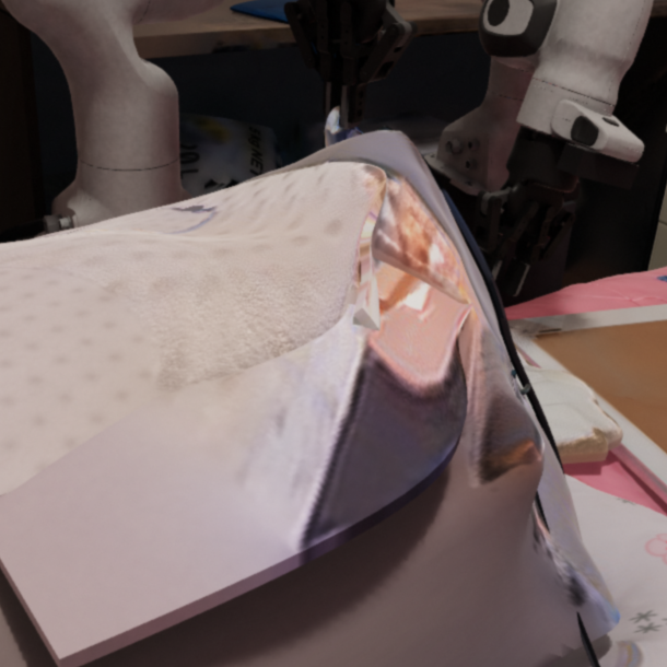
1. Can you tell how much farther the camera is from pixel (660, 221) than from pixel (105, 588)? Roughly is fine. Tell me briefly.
Just about 173 centimeters.
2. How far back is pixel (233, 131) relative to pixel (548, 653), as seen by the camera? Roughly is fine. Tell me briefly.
My estimate is 123 centimeters.
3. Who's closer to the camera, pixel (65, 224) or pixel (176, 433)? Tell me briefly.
That's pixel (176, 433).
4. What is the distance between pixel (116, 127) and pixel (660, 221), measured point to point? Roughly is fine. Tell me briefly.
Close to 140 centimeters.
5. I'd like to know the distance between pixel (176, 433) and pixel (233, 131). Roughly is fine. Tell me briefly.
Around 139 centimeters, point to point.
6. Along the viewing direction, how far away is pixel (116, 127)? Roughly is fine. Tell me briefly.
About 102 centimeters.
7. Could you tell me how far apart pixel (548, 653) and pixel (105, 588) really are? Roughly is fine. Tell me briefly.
Just about 26 centimeters.
